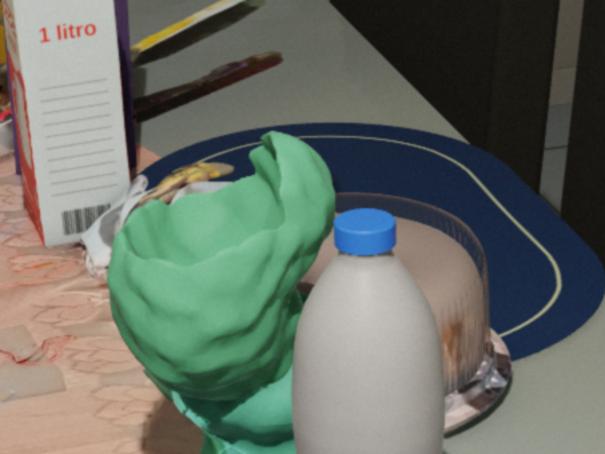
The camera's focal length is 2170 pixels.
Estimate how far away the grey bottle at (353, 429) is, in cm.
107.8
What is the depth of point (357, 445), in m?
1.050
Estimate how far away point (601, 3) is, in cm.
160.0
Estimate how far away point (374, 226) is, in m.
1.033
